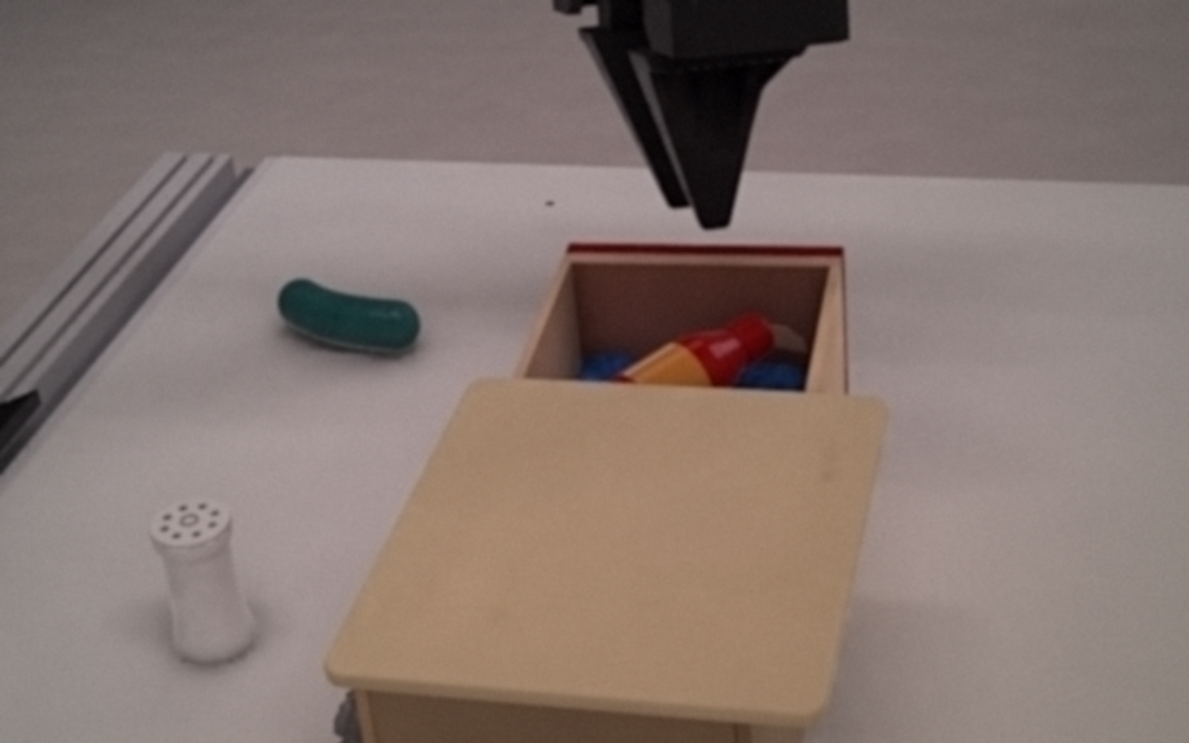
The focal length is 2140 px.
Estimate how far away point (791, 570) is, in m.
0.635
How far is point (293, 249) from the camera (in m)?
1.064
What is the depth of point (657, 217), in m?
1.060
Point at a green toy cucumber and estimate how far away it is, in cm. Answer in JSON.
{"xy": [392, 316], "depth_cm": 95.4}
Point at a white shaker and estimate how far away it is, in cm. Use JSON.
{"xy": [189, 539], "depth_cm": 75.8}
